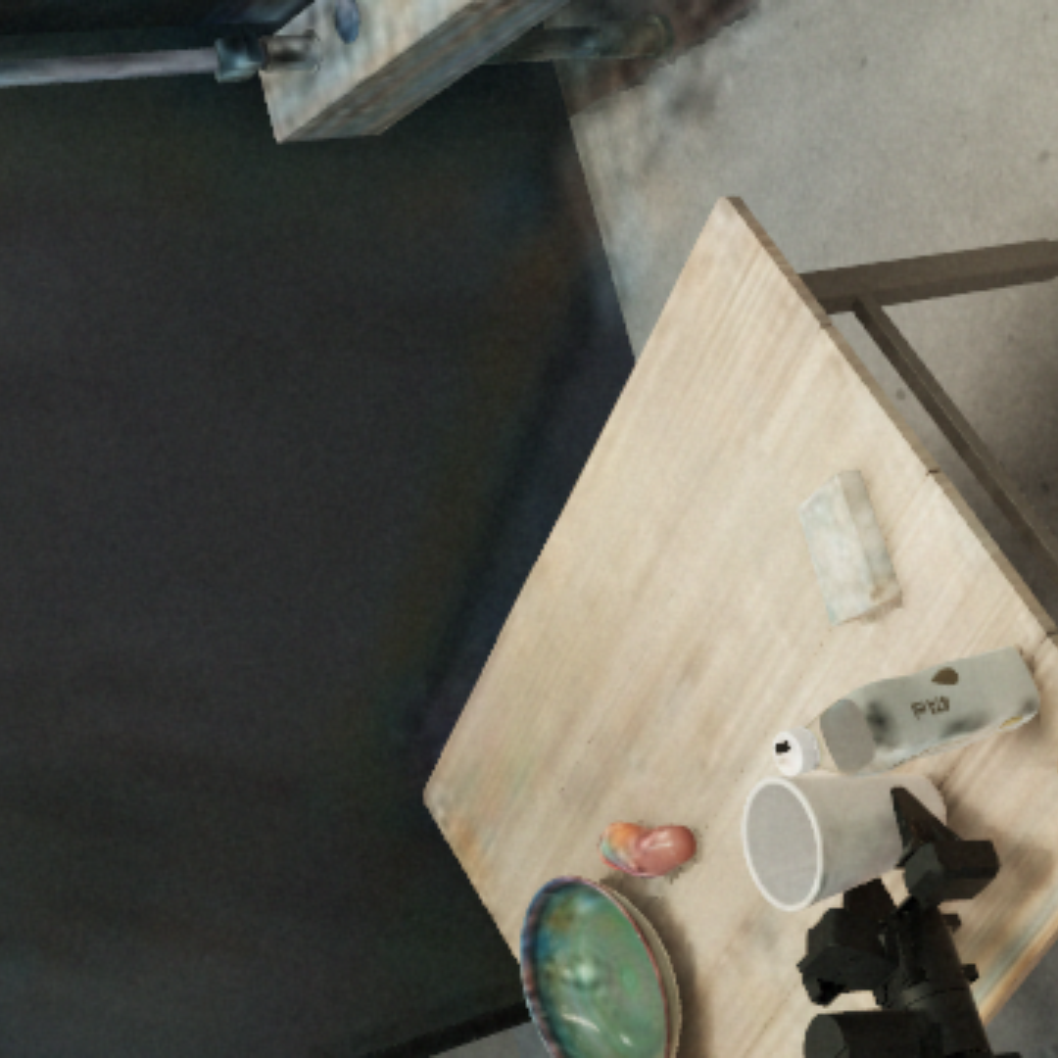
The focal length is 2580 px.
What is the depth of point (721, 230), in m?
2.008
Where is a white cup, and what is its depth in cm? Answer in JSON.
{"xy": [780, 827], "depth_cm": 190.4}
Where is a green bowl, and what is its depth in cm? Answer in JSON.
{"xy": [586, 977], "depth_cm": 231.7}
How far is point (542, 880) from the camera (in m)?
2.371
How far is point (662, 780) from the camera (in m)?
2.198
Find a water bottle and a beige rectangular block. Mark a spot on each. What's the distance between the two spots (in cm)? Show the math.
Water bottle: pixel (1006, 683), depth ≈ 180.8 cm
Beige rectangular block: pixel (868, 565), depth ≈ 190.8 cm
Difference in the image plane ≈ 12.6 cm
Depth difference = 190.8 - 180.8 = 10.0 cm
Total distance = √(difference in the image plane² + depth difference²) = √(12.6² + 10.0²) = 16.1 cm
